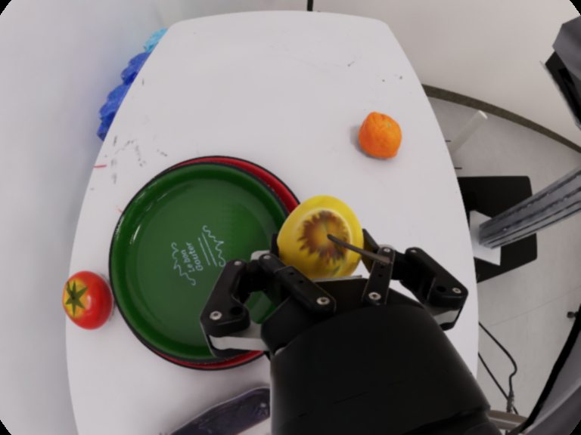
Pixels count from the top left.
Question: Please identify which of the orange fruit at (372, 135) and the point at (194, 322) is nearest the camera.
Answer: point at (194, 322)

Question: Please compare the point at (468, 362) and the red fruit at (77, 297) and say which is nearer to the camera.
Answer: red fruit at (77, 297)

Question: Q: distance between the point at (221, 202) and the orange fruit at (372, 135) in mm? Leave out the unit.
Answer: 208

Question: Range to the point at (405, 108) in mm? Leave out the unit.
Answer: 362

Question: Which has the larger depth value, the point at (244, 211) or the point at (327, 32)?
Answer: point at (327, 32)

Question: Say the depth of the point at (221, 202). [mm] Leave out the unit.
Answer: 285

